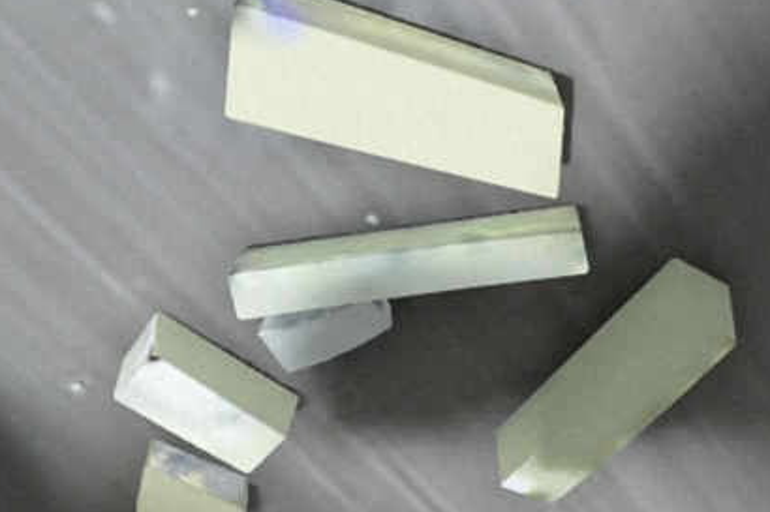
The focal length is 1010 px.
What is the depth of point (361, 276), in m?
0.157
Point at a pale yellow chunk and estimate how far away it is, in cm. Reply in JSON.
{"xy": [211, 494], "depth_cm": 18.7}
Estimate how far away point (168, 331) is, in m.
0.170
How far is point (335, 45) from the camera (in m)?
0.132
